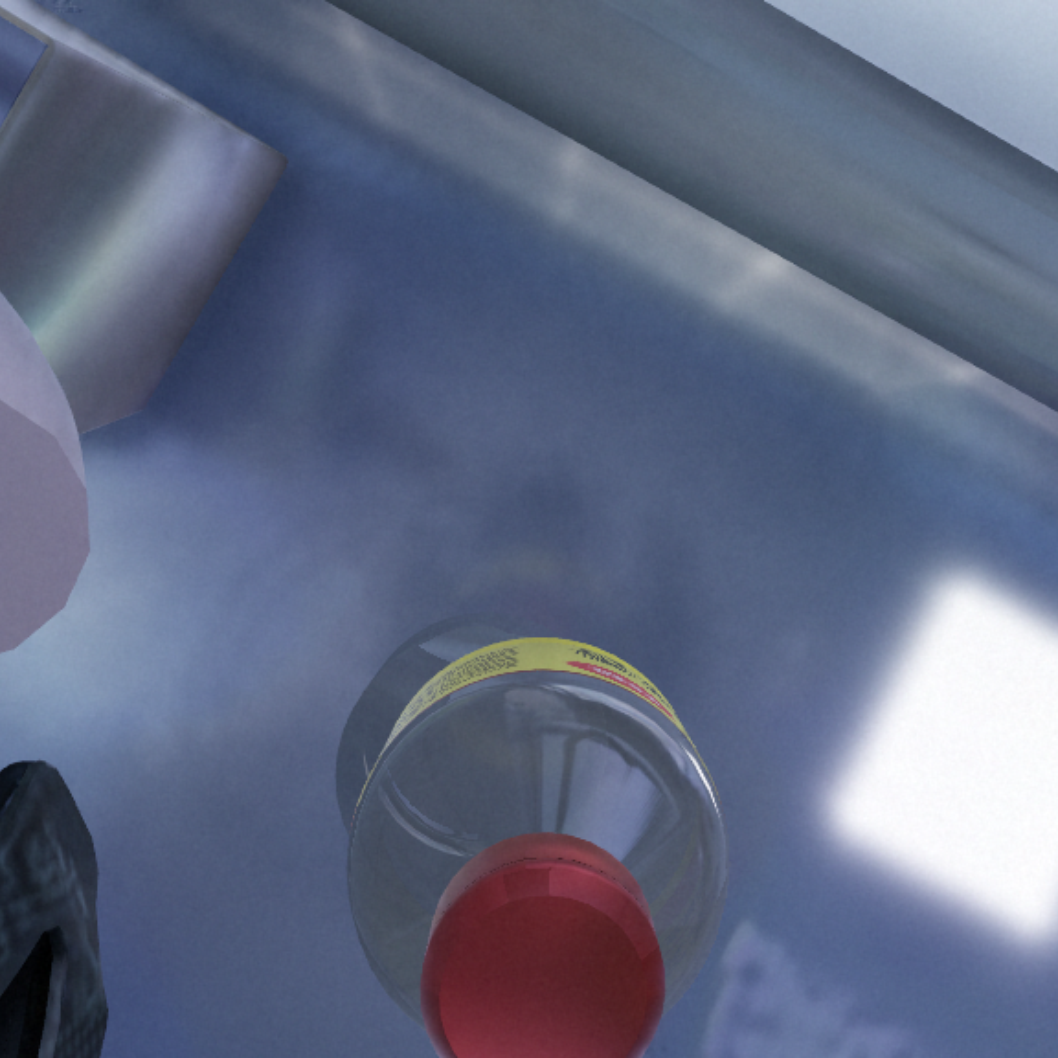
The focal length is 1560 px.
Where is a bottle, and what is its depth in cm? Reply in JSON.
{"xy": [476, 744], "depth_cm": 22.4}
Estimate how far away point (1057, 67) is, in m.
0.214
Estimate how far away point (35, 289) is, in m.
0.223
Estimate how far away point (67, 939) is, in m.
0.116
